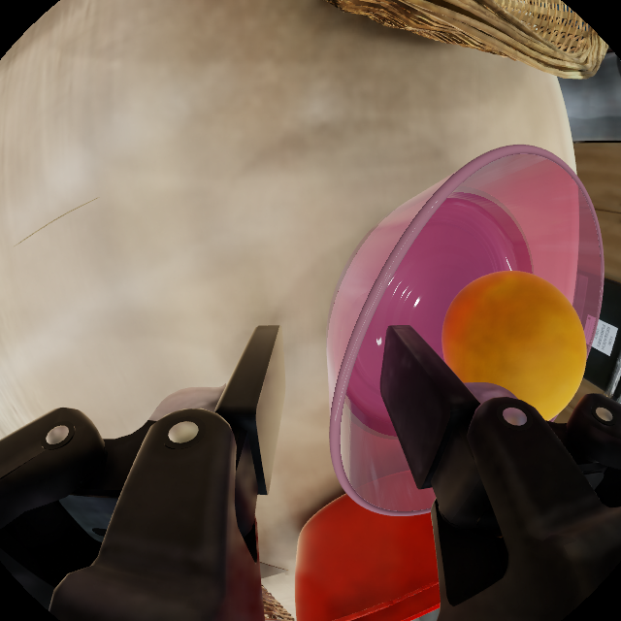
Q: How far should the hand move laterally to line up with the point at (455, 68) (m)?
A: right 0.055 m
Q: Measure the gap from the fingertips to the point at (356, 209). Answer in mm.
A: approx. 48 mm
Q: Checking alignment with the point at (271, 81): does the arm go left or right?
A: left
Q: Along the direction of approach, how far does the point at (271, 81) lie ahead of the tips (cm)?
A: approx. 1.7 cm
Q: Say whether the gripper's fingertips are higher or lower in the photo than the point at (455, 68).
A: lower
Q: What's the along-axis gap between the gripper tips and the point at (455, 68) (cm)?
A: approx. 3.3 cm
